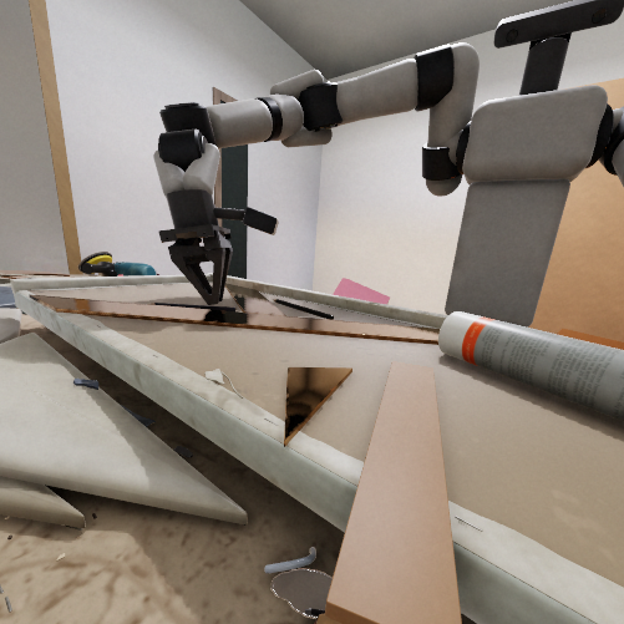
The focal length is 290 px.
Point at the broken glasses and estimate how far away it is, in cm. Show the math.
Position in the image: (299, 589)
Edges: (277, 597), (329, 576)
Apparent size = √((329 - 277)² + (597 - 576)²) = 56 px
Real size ≈ 2.7 cm
Depth = focal length × real size / apparent size = 290 × 2.7 / 56 = 14.0 cm
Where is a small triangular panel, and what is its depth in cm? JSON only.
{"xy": [307, 386], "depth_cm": 20.9}
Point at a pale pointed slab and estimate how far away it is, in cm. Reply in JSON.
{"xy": [46, 503], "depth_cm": 16.9}
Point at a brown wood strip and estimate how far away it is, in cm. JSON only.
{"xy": [396, 602], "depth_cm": 8.2}
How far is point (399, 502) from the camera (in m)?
0.12
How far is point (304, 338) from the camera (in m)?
0.34
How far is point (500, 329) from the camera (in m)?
0.26
